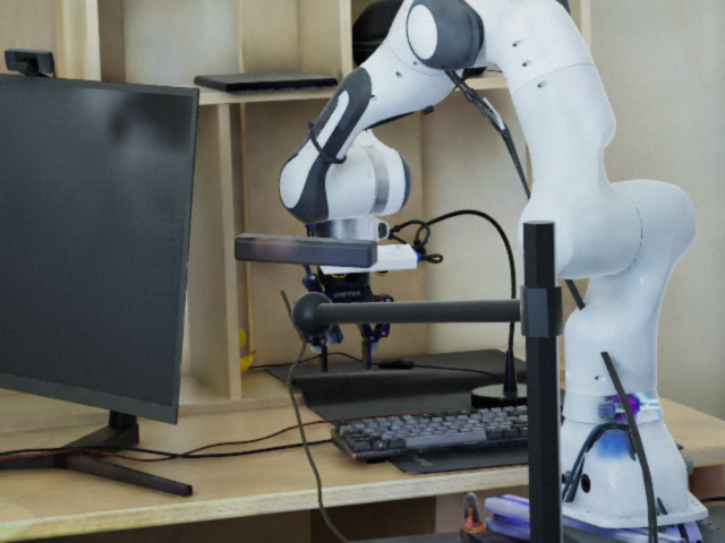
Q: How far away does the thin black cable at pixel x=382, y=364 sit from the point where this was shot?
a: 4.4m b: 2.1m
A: a
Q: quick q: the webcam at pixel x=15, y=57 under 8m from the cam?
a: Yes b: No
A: a
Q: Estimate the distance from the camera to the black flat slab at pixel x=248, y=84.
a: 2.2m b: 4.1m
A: b
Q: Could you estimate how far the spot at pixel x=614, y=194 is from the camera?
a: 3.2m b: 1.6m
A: a
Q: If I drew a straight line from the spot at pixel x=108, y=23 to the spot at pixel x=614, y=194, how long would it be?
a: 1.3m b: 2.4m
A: a
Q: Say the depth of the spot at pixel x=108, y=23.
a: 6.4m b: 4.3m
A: b
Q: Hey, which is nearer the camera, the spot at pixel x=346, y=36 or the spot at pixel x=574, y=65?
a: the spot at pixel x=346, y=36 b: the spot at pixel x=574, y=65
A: b
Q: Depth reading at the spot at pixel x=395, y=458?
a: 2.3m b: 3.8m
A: b
